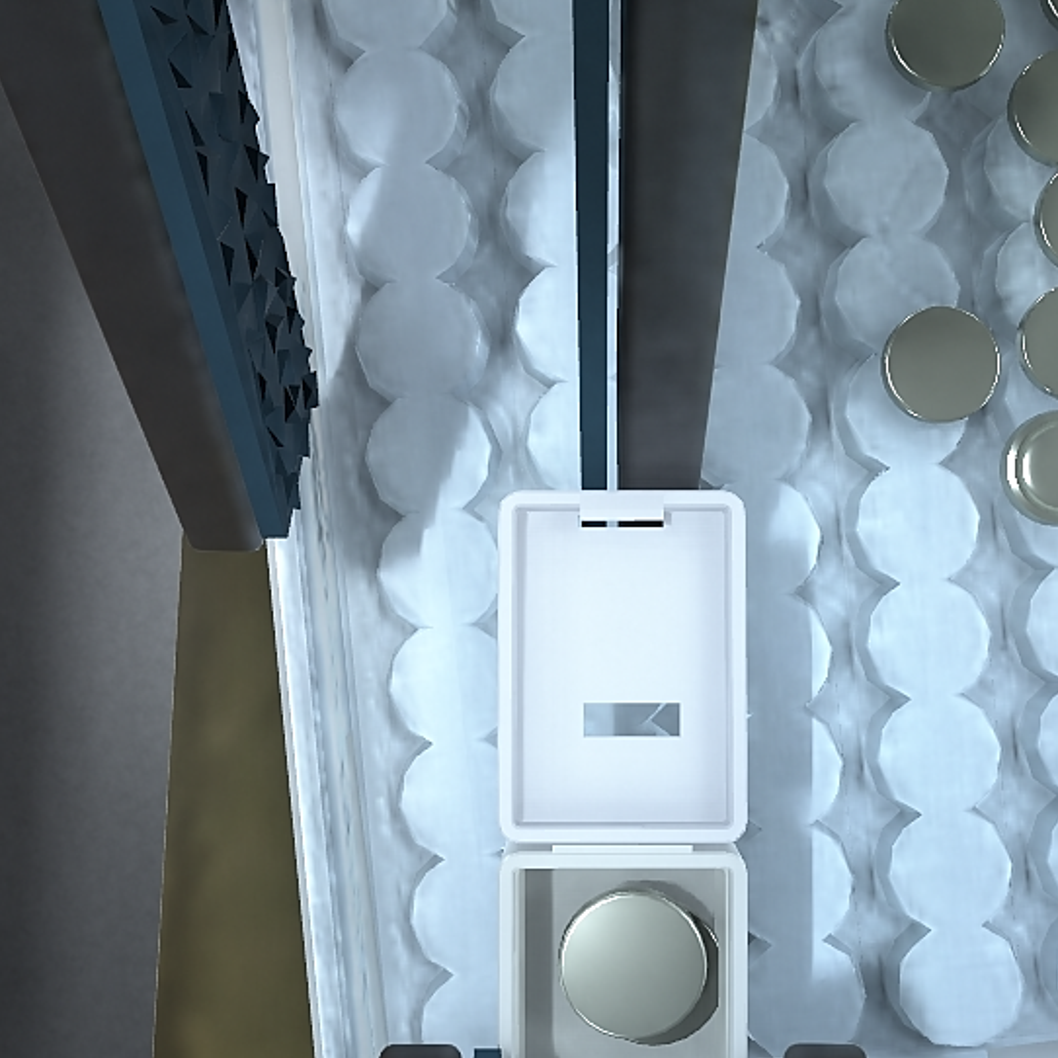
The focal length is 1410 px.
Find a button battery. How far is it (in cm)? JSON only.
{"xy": [627, 969], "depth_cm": 10.8}
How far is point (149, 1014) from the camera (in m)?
0.597
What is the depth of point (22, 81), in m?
0.081
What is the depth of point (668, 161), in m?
0.085
